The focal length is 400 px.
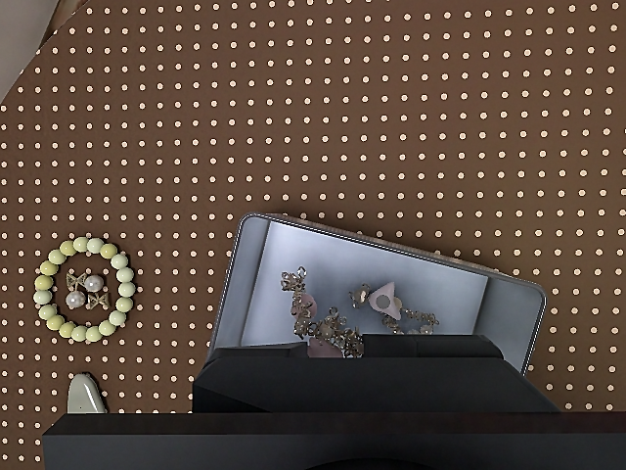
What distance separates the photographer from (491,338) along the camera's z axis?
0.225m

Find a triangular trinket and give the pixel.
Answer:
[381, 298]

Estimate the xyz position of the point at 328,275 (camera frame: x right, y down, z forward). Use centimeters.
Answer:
(1.0, 2.6, 25.7)

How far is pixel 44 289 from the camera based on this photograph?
0.266 meters

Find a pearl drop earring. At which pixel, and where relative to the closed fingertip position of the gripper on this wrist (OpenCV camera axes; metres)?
[75, 296], offset (-0.166, -0.009, 0.095)

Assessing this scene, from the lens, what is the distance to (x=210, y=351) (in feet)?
0.635

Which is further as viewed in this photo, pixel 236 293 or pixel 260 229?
pixel 260 229

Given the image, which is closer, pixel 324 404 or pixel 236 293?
pixel 324 404

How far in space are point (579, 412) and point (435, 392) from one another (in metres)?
0.023

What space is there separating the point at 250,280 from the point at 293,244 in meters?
0.036

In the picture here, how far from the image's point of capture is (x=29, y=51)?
0.887 metres

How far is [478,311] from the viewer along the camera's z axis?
0.250 metres

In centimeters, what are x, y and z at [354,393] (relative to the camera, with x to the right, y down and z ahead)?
(0.8, 3.2, 7.9)

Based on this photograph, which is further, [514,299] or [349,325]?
[349,325]

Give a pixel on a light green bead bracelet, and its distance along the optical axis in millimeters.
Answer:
[106, 250], 258 millimeters

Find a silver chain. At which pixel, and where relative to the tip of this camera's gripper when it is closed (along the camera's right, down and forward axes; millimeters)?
[424,330], offset (60, 9, 77)

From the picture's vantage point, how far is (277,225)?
0.845 ft

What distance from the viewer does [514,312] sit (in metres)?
0.206

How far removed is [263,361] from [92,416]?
33mm

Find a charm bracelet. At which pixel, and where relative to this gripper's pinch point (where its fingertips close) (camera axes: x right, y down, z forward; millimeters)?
(328,350), offset (-3, -3, -6)

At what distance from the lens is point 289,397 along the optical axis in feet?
0.258
